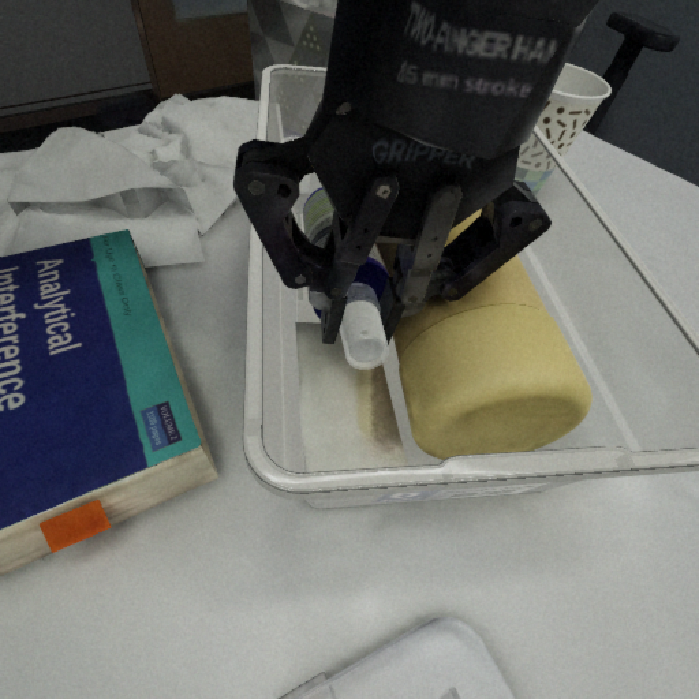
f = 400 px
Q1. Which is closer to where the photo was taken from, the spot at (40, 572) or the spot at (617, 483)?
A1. The spot at (40, 572) is closer to the camera.

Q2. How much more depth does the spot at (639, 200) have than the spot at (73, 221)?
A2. By about 152 millimeters.

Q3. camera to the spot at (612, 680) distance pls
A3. Roughly 195 millimeters.

